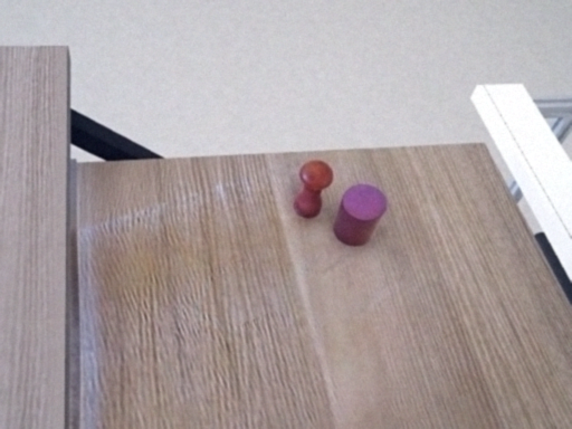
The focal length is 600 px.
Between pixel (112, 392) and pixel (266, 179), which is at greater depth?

Pixel (266, 179).

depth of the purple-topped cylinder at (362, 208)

Approximately 50.4 centimetres.

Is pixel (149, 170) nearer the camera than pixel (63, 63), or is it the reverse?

Pixel (63, 63).

